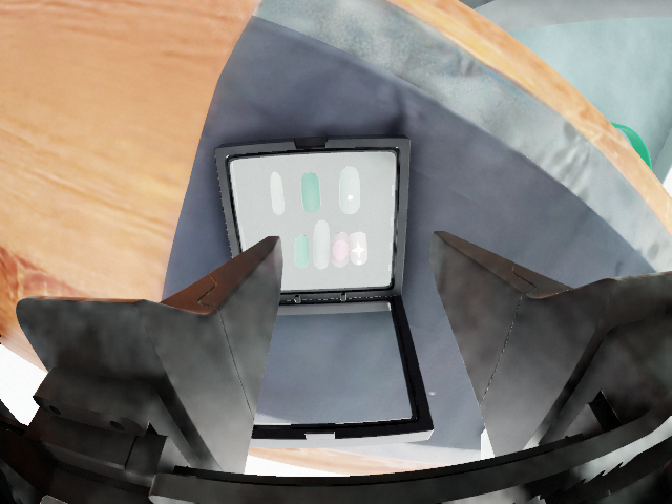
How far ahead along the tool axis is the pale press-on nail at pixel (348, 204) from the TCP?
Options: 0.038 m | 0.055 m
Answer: 0.055 m
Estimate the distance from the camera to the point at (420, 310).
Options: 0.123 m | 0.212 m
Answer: 0.212 m
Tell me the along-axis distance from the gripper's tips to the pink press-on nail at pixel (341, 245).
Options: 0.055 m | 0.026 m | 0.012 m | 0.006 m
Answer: 0.055 m
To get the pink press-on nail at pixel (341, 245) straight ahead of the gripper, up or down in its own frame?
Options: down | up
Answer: down
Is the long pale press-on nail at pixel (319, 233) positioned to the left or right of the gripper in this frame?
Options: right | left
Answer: left
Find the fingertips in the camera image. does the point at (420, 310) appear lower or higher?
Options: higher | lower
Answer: lower
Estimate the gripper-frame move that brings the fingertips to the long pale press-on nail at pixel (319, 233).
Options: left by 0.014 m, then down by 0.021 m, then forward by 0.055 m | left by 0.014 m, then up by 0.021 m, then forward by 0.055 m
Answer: left by 0.014 m, then down by 0.021 m, then forward by 0.055 m
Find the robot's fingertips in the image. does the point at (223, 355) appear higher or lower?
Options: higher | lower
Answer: lower
